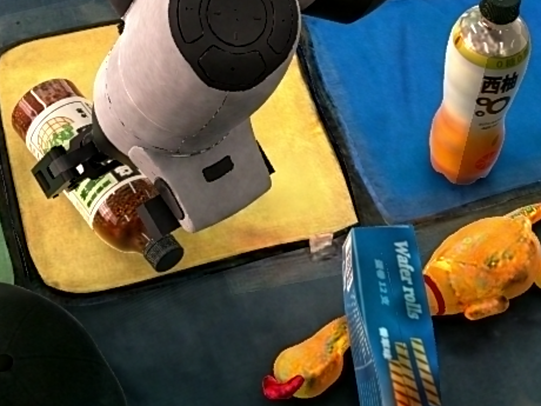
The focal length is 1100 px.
The difference in camera distance, pixel (46, 60) minus the orange drink bottle seen at (488, 52), is 19.8 cm.
Of pixel (31, 79) and the orange rubber chicken seen at (485, 248), the one in front from the camera's view is the orange rubber chicken seen at (485, 248).
The range from the camera to pixel (85, 190) is 90.5 cm.
Measured from the camera, pixel (219, 61) is 56.2 cm away.
From the orange drink bottle seen at (488, 52) to the orange rubber chicken seen at (485, 248) it is 15.7 cm.
Along the camera's viewing axis, pixel (31, 263) is 92.7 cm out.
